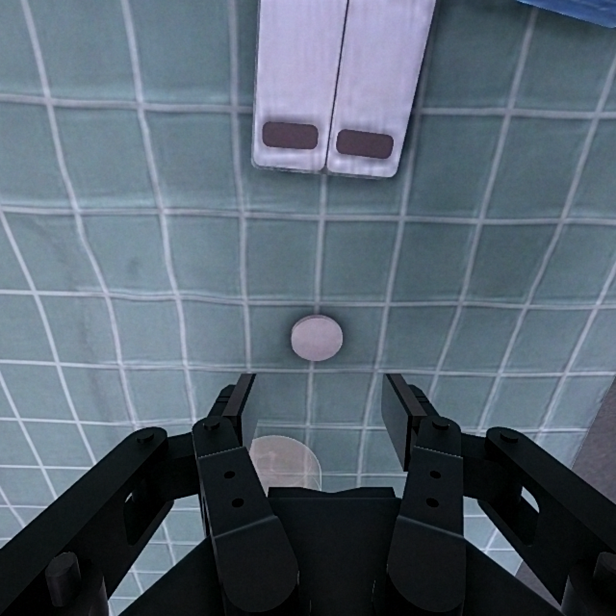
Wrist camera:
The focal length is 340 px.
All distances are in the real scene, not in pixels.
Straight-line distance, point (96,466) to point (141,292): 0.114 meters.
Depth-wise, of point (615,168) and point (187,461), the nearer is point (187,461).
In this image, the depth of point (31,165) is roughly 0.155 meters.
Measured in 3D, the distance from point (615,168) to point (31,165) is 0.266 meters.
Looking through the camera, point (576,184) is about 0.161 meters away.
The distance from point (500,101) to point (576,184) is 0.055 meters.
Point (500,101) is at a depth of 0.145 meters.
